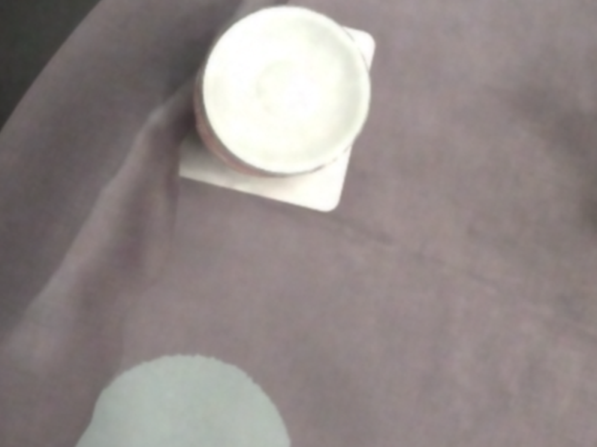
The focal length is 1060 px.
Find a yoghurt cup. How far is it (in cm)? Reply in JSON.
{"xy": [256, 108], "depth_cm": 29.7}
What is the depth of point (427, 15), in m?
0.36
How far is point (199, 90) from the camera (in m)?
0.30
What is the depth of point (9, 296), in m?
0.34
